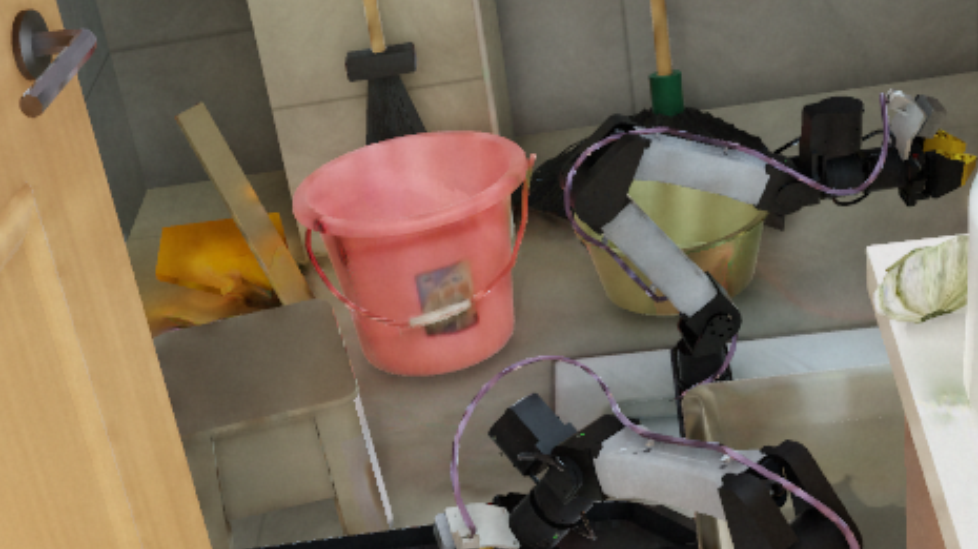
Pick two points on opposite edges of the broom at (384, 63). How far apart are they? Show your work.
True size: about 11.1 cm
Edge pixels: (347, 71), (416, 57)
Size in the image = sqrt((416 - 347)^2 + (71 - 57)^2) = 70 px
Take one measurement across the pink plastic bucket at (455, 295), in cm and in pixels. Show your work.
True size: about 38.5 cm
Edge pixels: (389, 372), (419, 134)
Size in the image = sqrt((419 - 389)^2 + (372 - 134)^2) = 240 px
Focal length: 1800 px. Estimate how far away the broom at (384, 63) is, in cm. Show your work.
Depth = focal length * true size / size in the image = 1800 * 11.1 / 70 = 285.4 cm
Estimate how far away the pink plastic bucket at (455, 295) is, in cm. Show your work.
Depth = focal length * true size / size in the image = 1800 * 38.5 / 240 = 288.8 cm
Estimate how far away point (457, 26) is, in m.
2.848
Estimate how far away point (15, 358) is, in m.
1.310
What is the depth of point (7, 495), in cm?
129.4
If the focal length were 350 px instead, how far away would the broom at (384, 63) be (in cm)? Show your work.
Depth = focal length * true size / size in the image = 350 * 11.1 / 70 = 55.5 cm
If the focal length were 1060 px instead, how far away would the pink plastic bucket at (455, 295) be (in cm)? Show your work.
Depth = focal length * true size / size in the image = 1060 * 38.5 / 240 = 170.0 cm
